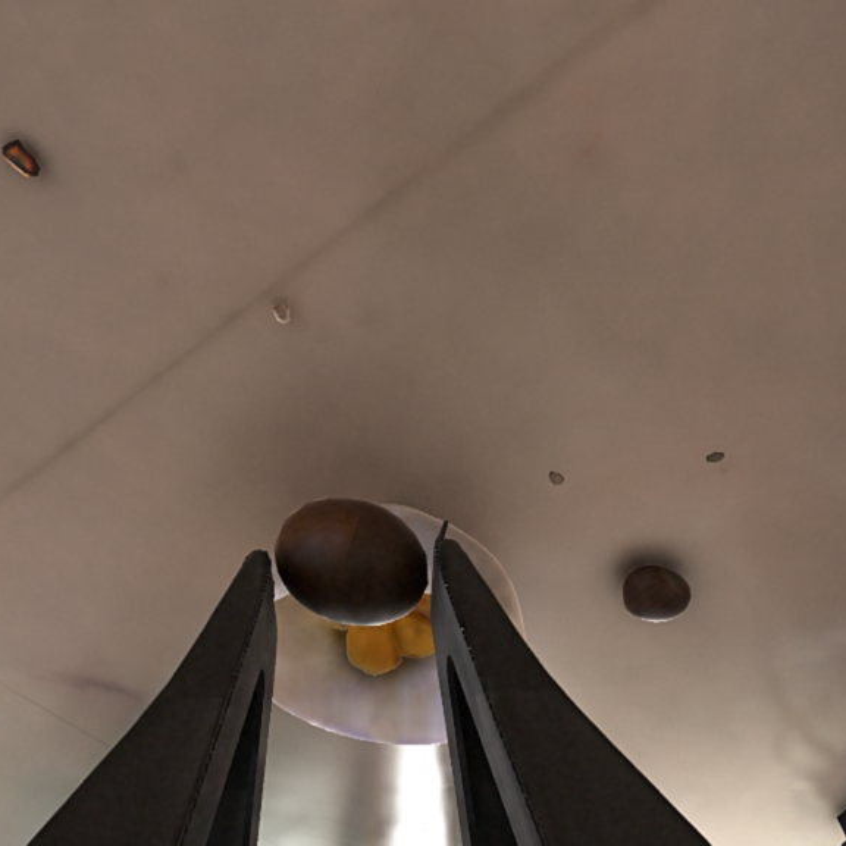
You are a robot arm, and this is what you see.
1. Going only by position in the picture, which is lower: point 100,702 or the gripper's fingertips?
Point 100,702 is lower in the picture.
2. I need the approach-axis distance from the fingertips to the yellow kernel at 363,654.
That'd be 6.6 cm.
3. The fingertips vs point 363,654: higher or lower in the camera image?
The fingertips are higher in the camera image.
